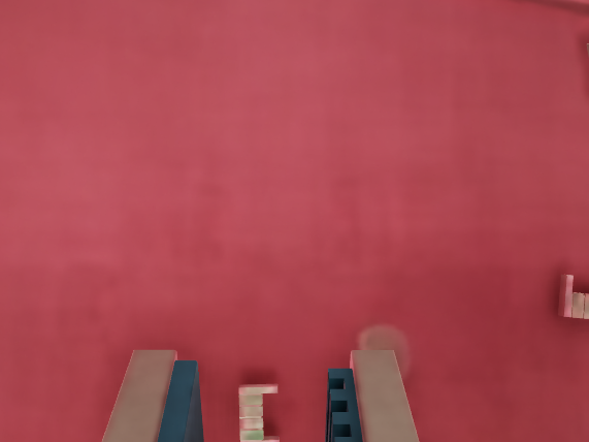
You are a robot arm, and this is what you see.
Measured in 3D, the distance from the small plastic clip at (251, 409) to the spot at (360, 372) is five centimetres.
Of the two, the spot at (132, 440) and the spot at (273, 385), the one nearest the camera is the spot at (132, 440).
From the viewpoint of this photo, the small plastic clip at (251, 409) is twelve centimetres away.
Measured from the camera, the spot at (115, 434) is seven centimetres away.
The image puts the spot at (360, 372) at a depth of eight centimetres.
